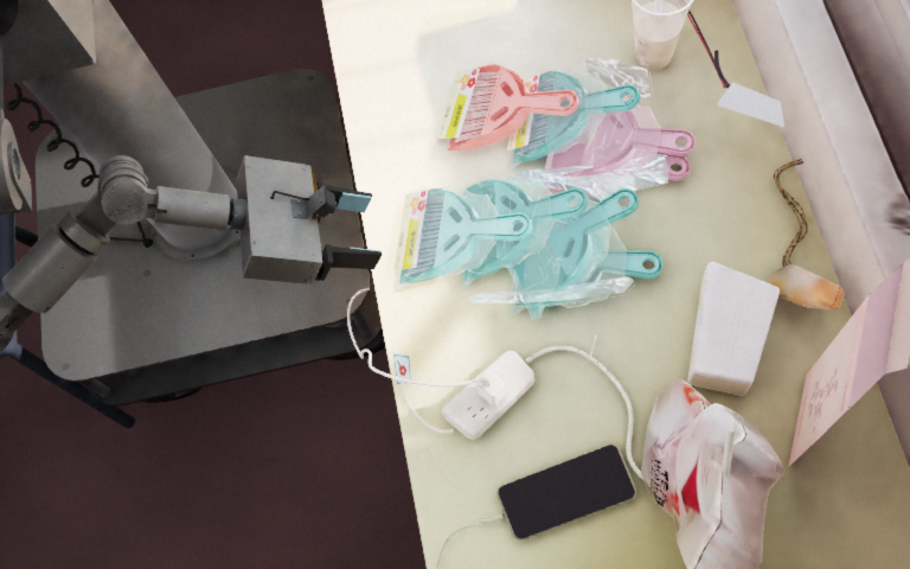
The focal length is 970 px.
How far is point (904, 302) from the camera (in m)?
0.945
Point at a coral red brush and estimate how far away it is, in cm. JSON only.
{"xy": [500, 107], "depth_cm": 138.5}
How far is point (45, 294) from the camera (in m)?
1.113
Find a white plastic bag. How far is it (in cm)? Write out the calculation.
Location: (716, 468)
Opposite edges: (686, 565), (726, 407)
Size in the image = √((726 − 686)² + (565 − 407)²) = 163 px
Actual size ≈ 18.5 cm
Depth = focal length × actual size ÷ size in the image = 970 × 18.5 ÷ 163 = 110.1 cm
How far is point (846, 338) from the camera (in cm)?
103.7
